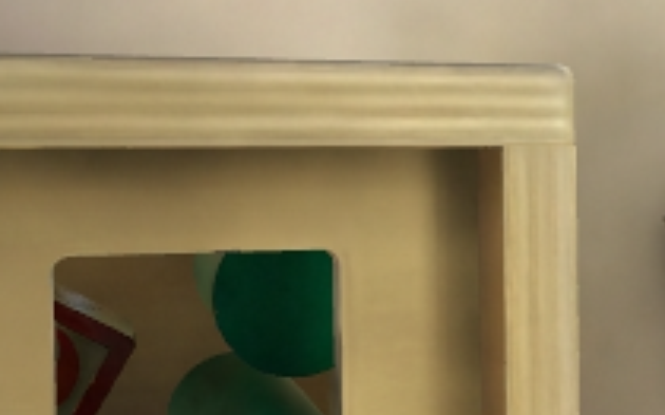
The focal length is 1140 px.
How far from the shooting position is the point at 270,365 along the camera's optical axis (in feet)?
0.67

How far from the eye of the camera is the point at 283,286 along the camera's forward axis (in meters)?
0.20

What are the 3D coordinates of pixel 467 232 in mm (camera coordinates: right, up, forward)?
(18, -3, 151)

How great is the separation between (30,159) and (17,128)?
12mm

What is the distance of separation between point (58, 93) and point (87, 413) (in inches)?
4.39

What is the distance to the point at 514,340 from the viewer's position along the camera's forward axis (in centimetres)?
14.2

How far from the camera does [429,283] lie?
15.1 cm

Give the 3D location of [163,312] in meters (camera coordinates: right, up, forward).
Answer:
(-0.036, -0.023, 0.261)

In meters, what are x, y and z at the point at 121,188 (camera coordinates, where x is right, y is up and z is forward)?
(-0.025, 0.002, 0.144)

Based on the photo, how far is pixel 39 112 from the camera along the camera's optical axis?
131mm

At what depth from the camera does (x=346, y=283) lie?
14.9 cm

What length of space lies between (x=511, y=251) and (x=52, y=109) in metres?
0.06

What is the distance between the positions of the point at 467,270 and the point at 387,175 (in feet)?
0.05

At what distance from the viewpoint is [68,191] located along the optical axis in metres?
0.14

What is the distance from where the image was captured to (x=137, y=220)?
14.4 cm

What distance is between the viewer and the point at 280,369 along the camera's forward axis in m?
0.20
